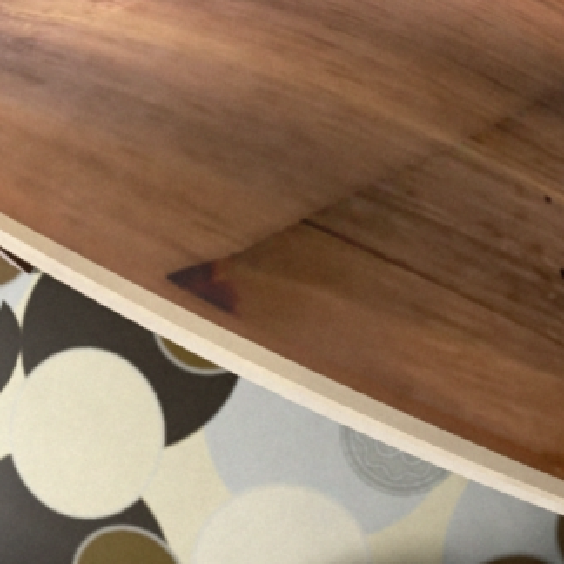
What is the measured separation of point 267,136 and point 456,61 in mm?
65

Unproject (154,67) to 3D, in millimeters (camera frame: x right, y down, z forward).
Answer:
(-36, -60, 124)

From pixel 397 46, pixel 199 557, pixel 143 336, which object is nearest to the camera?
pixel 397 46

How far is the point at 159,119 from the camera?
11.7 cm

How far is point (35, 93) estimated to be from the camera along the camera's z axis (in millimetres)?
121

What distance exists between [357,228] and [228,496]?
0.47m

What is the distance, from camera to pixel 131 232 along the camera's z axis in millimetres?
106

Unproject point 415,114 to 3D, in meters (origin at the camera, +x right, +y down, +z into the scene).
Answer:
(0.035, -0.045, 0.120)

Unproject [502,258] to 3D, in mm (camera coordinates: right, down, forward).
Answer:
(52, -6, 106)

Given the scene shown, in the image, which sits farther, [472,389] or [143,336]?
[143,336]

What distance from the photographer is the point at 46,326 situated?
1.848 ft

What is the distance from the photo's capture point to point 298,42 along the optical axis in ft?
0.42

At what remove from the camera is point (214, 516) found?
0.49 meters

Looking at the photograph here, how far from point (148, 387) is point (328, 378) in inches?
19.17

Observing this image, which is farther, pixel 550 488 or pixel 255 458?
pixel 255 458

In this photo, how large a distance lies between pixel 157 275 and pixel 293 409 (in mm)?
461

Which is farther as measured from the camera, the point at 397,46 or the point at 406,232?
the point at 397,46

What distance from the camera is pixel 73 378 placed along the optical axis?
54.2 cm

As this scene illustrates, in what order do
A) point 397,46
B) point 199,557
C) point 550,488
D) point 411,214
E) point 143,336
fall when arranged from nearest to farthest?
point 550,488 → point 411,214 → point 397,46 → point 199,557 → point 143,336

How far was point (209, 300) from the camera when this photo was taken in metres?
0.10

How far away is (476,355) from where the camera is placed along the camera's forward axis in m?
0.10

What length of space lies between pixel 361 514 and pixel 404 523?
0.173 feet

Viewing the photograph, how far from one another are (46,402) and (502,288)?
564mm
